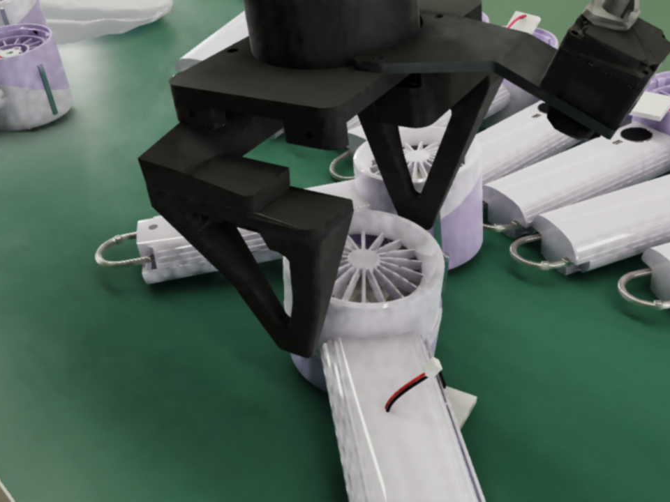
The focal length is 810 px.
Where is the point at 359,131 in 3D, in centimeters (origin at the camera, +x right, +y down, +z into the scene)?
(1.5, -7.5, 50.2)

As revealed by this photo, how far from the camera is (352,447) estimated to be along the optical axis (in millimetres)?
267

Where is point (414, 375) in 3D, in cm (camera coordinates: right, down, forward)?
(2.9, 4.5, 28.8)

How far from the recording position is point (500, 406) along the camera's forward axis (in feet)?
1.064

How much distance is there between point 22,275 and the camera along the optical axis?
1.338ft

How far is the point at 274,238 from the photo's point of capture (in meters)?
0.235

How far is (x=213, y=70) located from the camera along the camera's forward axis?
0.844 ft

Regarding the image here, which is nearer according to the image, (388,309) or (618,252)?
(388,309)

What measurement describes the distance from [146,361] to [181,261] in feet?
0.189

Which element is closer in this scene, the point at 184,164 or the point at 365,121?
the point at 184,164

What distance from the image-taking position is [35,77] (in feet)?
1.799

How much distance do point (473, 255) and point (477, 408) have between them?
0.107 m

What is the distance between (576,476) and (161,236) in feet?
0.711

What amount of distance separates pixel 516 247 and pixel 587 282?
0.128 ft

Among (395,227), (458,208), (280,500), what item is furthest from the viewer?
(458,208)

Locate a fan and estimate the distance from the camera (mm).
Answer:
[15,85], 544 mm

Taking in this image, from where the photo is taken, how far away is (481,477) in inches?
11.51

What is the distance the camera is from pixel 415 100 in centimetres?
26.3
